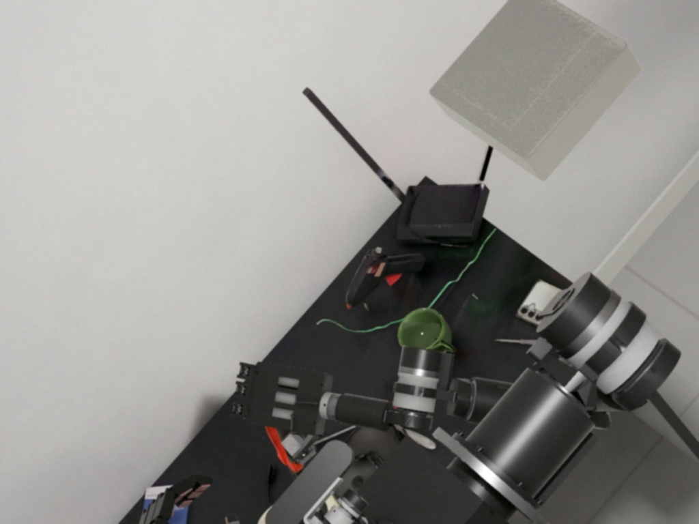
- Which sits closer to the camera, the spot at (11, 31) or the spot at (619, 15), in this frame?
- The spot at (11, 31), by the look of it.
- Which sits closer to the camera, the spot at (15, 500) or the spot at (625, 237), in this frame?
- The spot at (15, 500), by the look of it.
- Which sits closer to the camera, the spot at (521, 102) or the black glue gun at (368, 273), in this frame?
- The spot at (521, 102), by the look of it.
